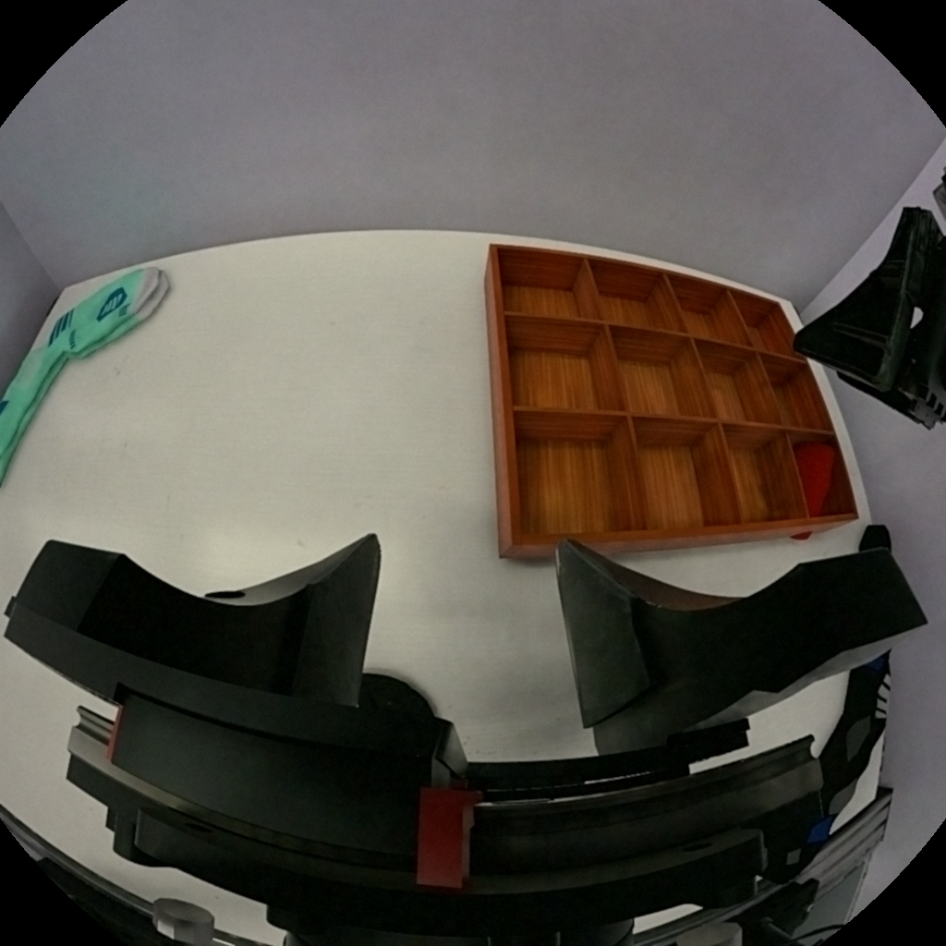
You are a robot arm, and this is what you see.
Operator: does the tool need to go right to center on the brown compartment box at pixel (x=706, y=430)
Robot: yes
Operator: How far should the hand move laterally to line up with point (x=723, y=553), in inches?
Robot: right by 8.3 in
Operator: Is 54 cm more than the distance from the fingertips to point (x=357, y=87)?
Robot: yes
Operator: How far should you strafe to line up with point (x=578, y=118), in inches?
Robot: right by 4.0 in
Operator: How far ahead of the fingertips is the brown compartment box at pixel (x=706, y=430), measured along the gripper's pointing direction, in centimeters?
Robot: about 14.1 cm
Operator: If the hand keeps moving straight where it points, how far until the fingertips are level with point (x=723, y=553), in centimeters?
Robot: about 7.2 cm
